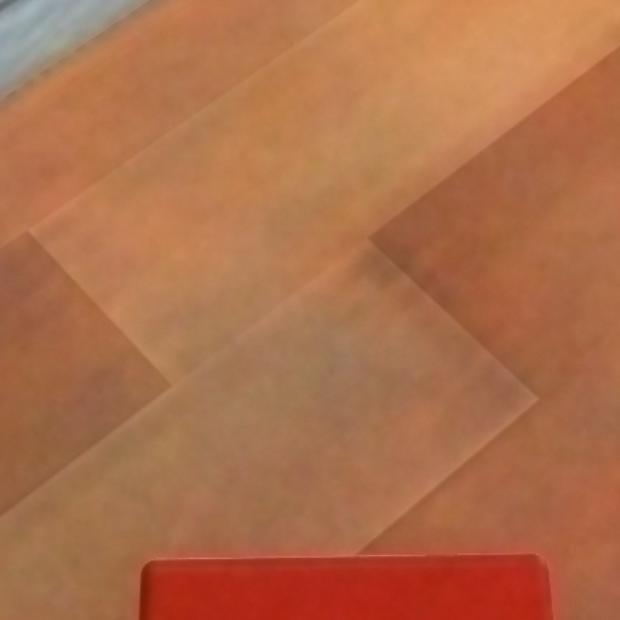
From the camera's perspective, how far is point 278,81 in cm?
19.0

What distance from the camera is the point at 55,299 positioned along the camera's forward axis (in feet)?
0.570

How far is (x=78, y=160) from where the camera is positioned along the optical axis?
0.184 m

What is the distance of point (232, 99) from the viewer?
0.189 metres

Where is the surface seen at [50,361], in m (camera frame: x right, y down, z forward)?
(-0.032, 0.006, 0.169)

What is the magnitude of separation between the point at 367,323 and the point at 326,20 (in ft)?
0.159

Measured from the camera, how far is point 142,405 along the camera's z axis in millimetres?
166

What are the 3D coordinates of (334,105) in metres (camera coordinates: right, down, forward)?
(0.003, -0.027, 0.188)

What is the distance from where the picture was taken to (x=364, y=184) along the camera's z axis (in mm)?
182

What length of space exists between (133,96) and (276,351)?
0.143 feet

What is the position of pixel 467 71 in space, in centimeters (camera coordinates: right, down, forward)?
(2.1, -3.2, 19.1)

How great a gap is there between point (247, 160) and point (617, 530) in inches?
2.64

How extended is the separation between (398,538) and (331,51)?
7.1 cm

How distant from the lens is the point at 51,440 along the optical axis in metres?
0.164

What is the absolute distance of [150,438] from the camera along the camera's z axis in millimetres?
164

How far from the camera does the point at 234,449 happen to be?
0.163m
